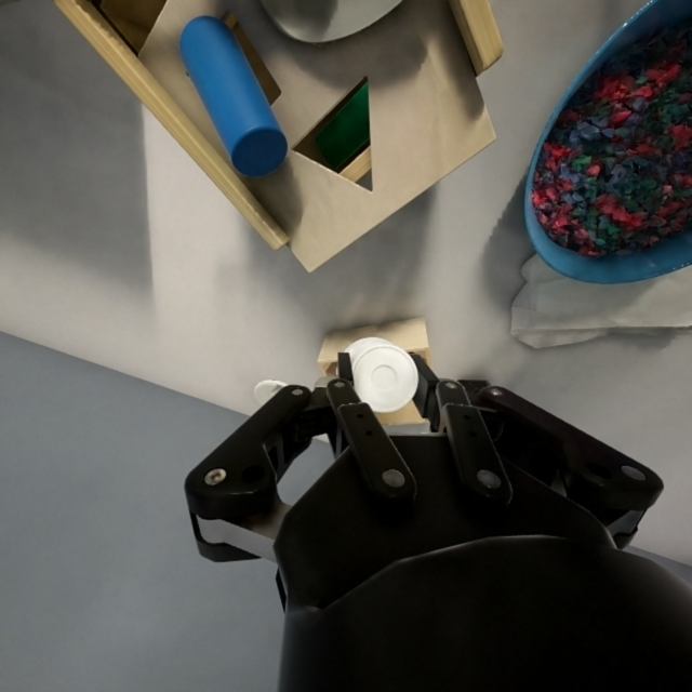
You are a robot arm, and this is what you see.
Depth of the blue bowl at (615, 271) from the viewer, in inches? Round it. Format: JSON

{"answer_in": 9}

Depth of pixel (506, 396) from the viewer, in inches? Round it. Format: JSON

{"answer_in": 5}

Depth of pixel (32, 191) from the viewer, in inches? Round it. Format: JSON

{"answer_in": 12}

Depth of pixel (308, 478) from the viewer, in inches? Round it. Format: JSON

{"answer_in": 19}

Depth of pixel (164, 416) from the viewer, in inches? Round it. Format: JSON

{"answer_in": 18}

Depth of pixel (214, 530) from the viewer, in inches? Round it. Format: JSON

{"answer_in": 3}

